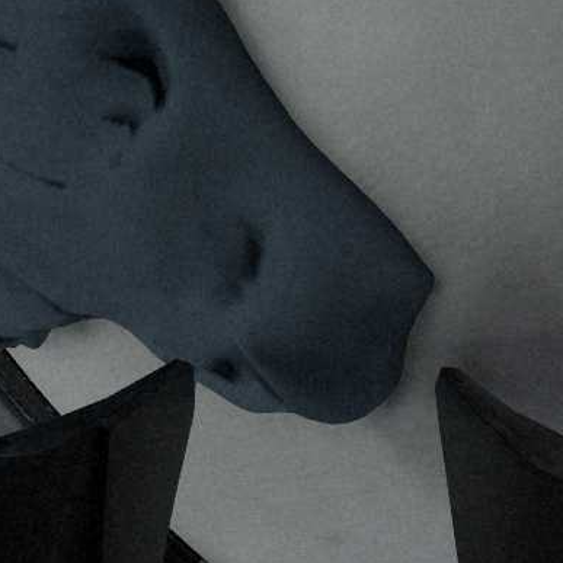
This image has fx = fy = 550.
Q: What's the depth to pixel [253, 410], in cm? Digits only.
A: 19.0
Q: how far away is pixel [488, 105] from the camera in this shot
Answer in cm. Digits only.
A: 10.8
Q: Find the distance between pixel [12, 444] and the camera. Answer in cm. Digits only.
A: 8.1
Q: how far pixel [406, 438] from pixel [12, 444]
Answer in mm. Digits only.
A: 139
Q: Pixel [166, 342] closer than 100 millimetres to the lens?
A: No
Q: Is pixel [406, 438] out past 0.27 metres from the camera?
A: No
